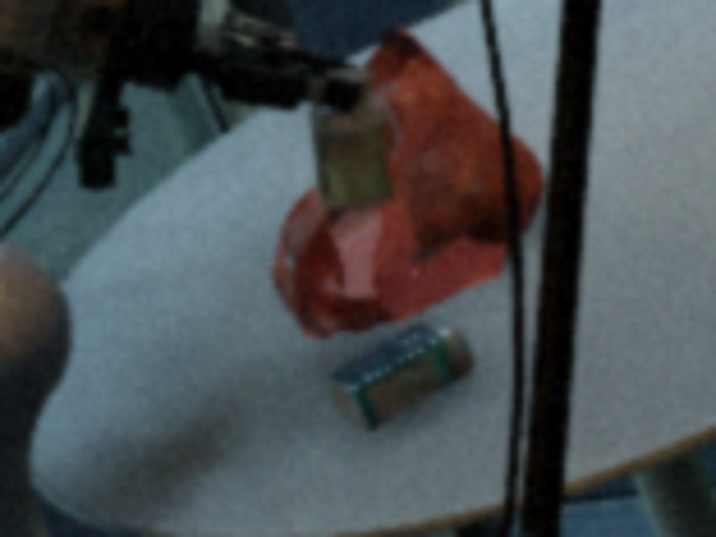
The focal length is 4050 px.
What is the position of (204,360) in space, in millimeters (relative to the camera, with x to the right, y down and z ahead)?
(-117, 70, 3071)

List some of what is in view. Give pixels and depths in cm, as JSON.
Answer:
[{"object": "pill bottle", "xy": [346, 158], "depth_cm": 291.0}, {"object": "blue container", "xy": [406, 355], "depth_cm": 285.5}]

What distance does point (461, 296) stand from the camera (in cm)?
299.8

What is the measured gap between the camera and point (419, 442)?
110.95 inches

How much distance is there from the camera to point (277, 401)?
296.1 cm

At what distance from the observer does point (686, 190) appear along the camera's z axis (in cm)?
301.0

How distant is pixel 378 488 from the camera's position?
9.126ft

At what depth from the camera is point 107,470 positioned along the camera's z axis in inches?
116.85

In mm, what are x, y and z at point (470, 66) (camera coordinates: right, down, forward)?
(94, -168, 3377)

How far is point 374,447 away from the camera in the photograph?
283.8cm

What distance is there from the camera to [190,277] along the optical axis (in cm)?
321.7
